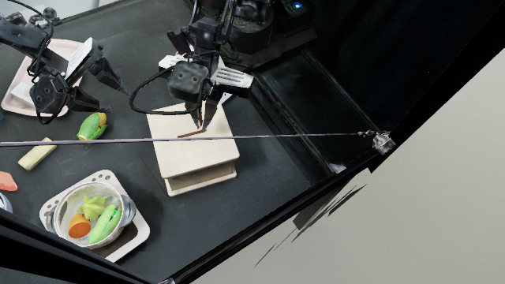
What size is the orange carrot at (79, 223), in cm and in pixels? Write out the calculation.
Physical span ≈ 4.6 cm
Edge pixels: (79, 213), (79, 238)
Span in pixels = 238 - 213 = 25 px
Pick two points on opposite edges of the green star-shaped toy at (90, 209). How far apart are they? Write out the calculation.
Physical span ≈ 4.3 cm
Edge pixels: (86, 218), (97, 196)
Span in pixels = √((97 - 86)² + (218 - 196)²) = 25 px
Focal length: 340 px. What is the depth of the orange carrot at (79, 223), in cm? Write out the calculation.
Distance from the camera = focal length × physical span / span in pixels = 340 × 4.6 / 25 = 62.6 cm
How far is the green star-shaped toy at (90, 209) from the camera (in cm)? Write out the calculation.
Distance from the camera = focal length × physical span / span in pixels = 340 × 4.3 / 25 = 58.5 cm
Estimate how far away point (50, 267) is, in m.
0.24
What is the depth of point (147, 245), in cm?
66.9
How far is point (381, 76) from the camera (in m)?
0.73
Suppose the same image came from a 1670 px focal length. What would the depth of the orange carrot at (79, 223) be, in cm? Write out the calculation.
Distance from the camera = focal length × physical span / span in pixels = 1670 × 4.6 / 25 = 307.3 cm
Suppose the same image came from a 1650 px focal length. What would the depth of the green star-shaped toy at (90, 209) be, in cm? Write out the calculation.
Distance from the camera = focal length × physical span / span in pixels = 1650 × 4.3 / 25 = 283.8 cm
